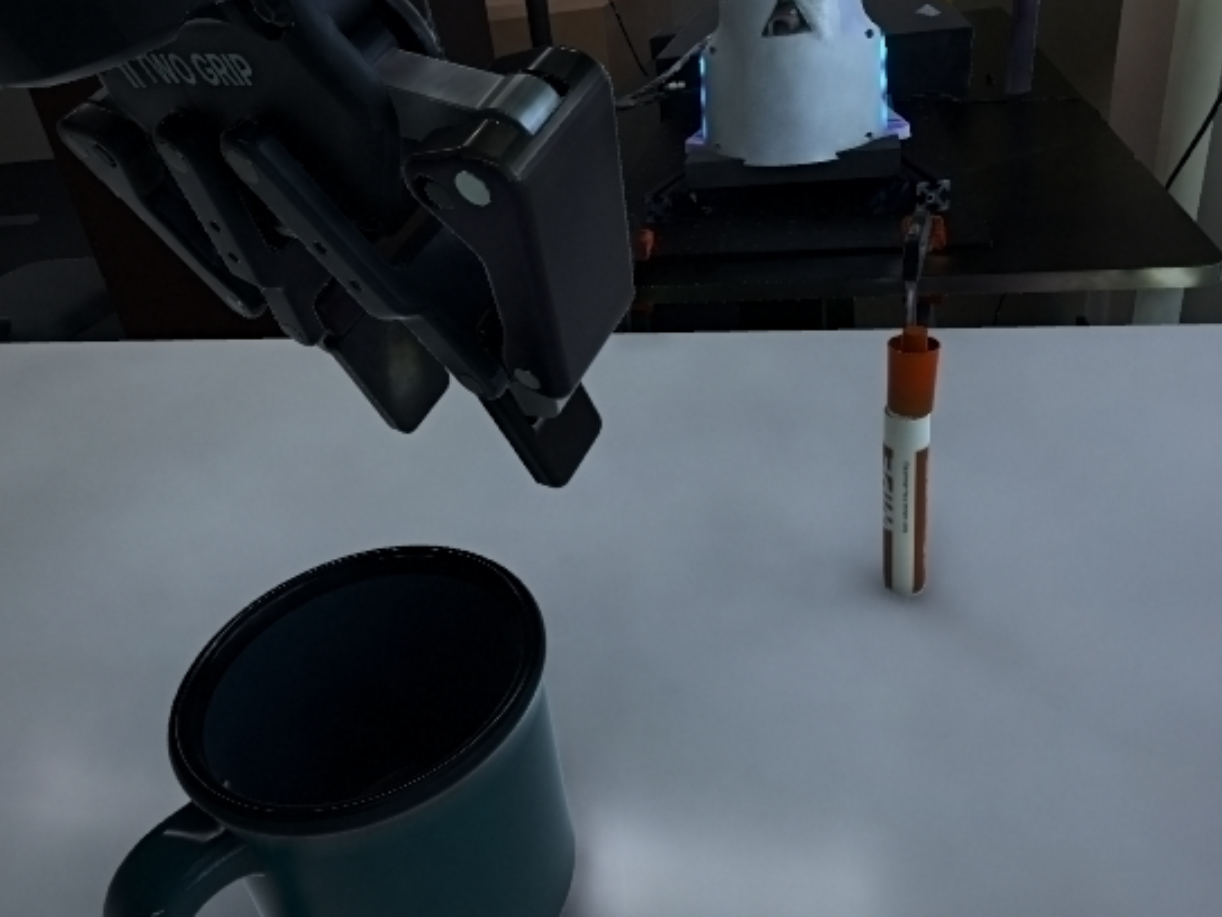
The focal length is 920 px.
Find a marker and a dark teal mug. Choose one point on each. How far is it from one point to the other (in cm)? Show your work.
Marker: pixel (901, 565), depth ≈ 37.8 cm
Dark teal mug: pixel (315, 720), depth ≈ 31.0 cm
Difference across the image ≈ 22.6 cm
Depth difference = 37.8 - 31.0 = 6.8 cm
Distance = √(difference across the image² + depth difference²) = √(22.6² + 6.8²) = 23.6 cm
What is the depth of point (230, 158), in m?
0.16
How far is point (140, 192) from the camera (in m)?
0.21
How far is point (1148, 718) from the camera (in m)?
0.32
